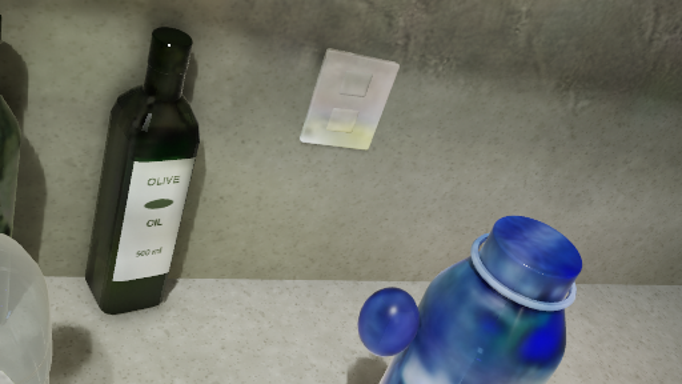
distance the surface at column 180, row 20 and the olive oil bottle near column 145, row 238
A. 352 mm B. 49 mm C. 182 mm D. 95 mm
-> C
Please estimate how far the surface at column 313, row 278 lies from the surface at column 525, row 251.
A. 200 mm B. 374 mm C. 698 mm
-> B
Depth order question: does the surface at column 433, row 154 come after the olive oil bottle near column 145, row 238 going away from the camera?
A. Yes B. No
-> A
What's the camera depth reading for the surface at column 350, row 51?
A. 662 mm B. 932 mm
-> A
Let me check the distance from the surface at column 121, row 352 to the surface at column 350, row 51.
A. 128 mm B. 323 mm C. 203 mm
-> B
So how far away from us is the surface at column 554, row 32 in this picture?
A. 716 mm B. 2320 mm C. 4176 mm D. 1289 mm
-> A
